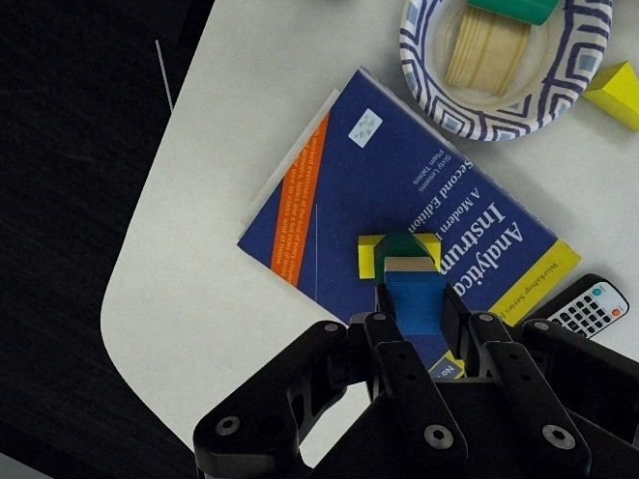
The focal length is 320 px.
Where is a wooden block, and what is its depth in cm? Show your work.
Location: (500, 55)
Opposite edges: (454, 42), (520, 60)
Span in pixels = √((520 - 454)² + (60 - 42)²) = 68 px
True span ≈ 5.6 cm
Distance = focal length · true span / span in pixels = 320 · 5.6 / 68 = 26.4 cm
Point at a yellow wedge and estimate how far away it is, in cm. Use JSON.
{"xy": [621, 92], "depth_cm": 24.4}
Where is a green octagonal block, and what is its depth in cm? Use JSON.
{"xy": [393, 240], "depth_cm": 21.1}
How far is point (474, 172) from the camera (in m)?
0.25
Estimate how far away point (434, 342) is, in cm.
29.2
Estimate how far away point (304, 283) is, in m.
0.28
